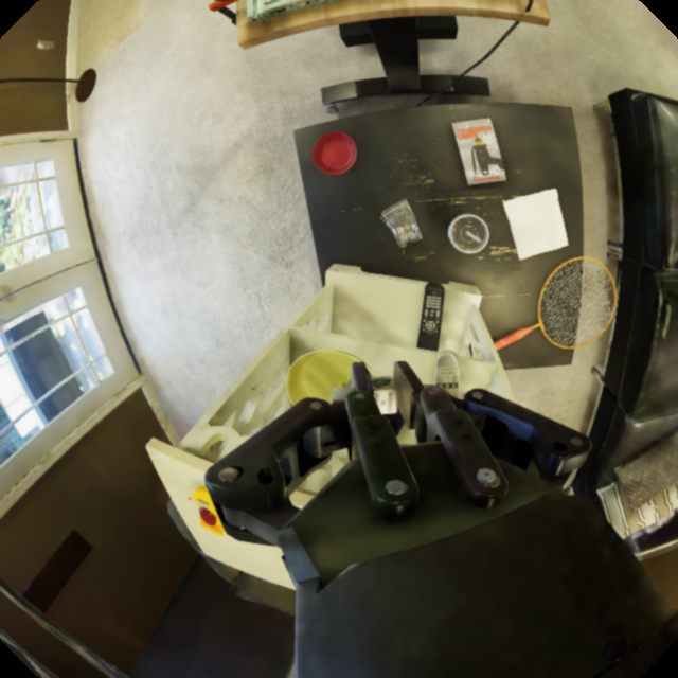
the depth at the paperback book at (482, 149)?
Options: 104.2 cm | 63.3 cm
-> 63.3 cm
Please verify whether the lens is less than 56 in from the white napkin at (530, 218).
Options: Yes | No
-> Yes
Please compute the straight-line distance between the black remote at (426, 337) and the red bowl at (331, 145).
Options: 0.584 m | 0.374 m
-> 0.584 m
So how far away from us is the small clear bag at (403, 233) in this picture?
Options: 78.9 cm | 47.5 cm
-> 78.9 cm
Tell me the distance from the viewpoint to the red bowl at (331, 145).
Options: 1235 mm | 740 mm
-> 740 mm
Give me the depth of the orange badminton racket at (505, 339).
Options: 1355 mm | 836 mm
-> 836 mm
